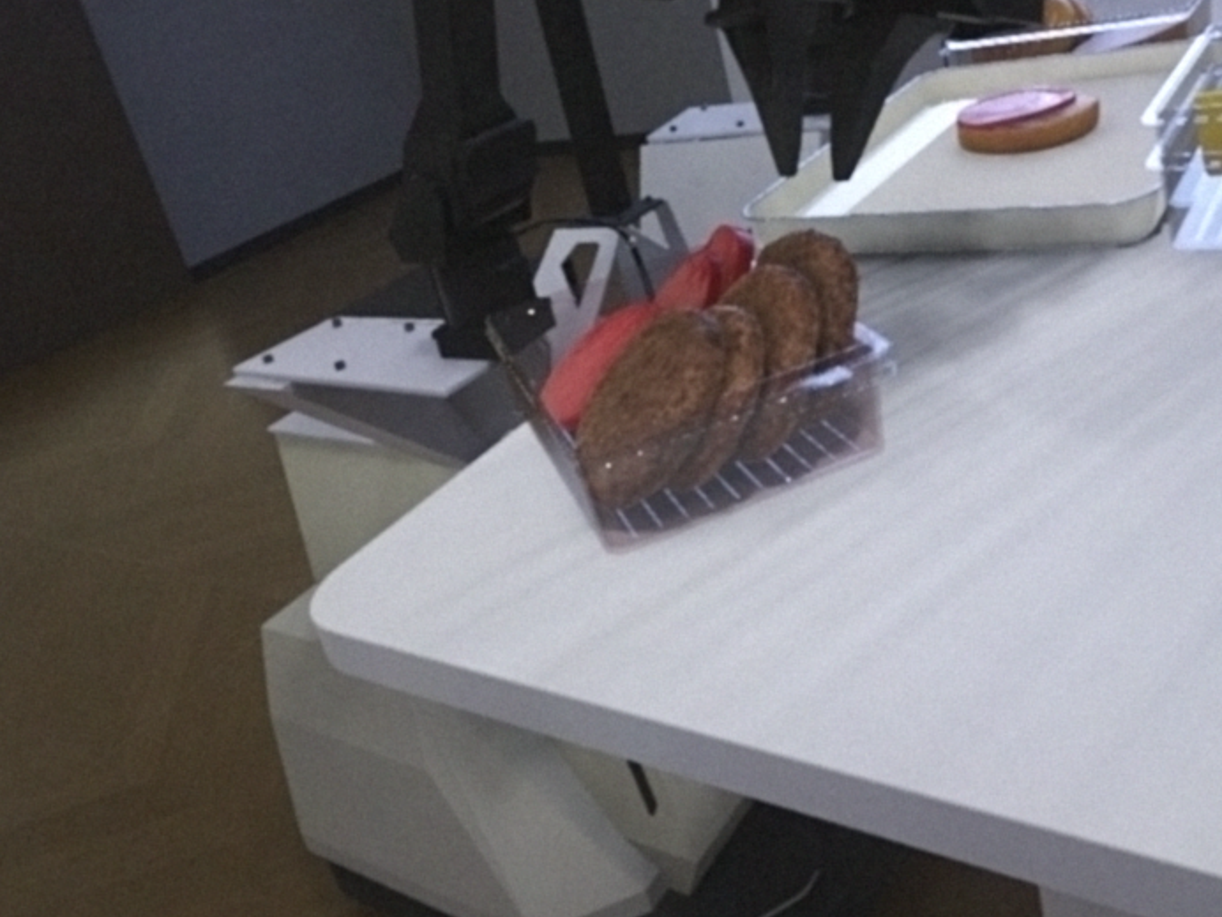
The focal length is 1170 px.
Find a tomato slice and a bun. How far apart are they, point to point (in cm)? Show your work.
Tomato slice: pixel (1003, 110), depth ≈ 83.1 cm
Bun: pixel (1062, 121), depth ≈ 80.3 cm
Offset across the image ≈ 3.4 cm
Depth offset = 83.1 − 80.3 = 2.8 cm
Distance = √(offset across the image² + depth offset²) = √(3.4² + 2.8²) = 4.4 cm
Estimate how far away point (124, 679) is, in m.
2.047
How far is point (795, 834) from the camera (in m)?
1.217
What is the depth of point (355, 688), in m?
1.216
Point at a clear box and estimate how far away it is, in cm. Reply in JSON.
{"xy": [707, 474], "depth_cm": 46.0}
